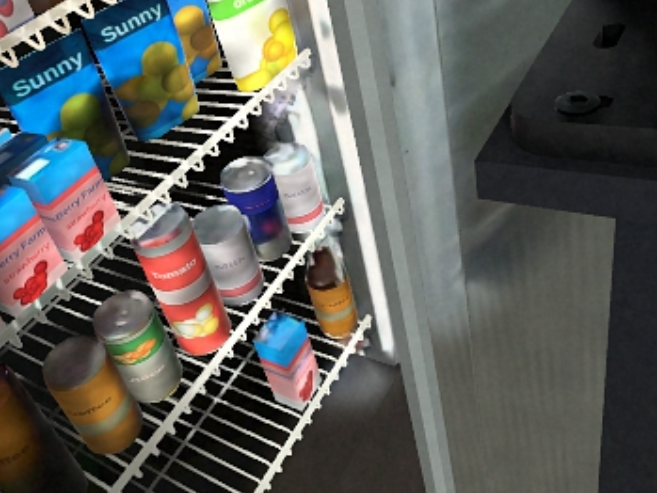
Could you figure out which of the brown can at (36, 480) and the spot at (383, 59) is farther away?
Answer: the spot at (383, 59)
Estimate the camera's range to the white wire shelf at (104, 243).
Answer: 0.430m
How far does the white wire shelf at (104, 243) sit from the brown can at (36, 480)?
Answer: 0.175m
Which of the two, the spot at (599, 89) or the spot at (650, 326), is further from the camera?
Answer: the spot at (650, 326)
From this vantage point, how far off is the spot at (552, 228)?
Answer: 0.721m
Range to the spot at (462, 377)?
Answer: 0.893m
